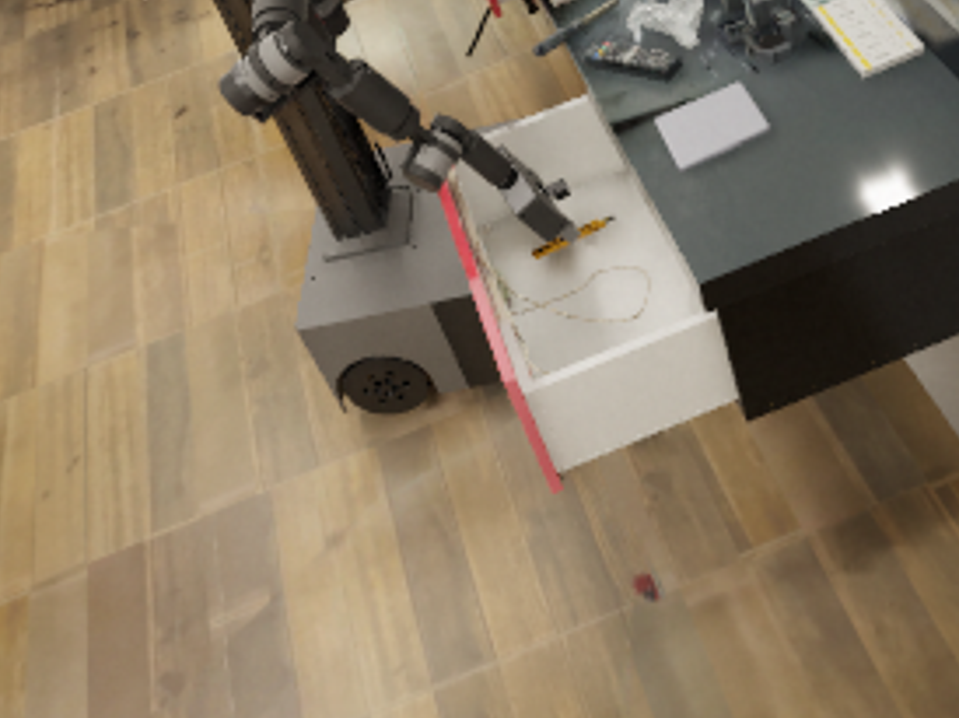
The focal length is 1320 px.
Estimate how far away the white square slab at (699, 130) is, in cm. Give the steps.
Real size ≈ 13.5 cm
Edges: (668, 145), (755, 105)
Size in pixels = sqrt((755 - 668)^2 + (145 - 105)^2) = 96 px
Distance = focal length * real size / size in pixels = 1320 * 13.5 / 96 = 185.6 cm
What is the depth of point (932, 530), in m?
2.353
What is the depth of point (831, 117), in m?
1.796
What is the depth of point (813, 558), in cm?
236.8
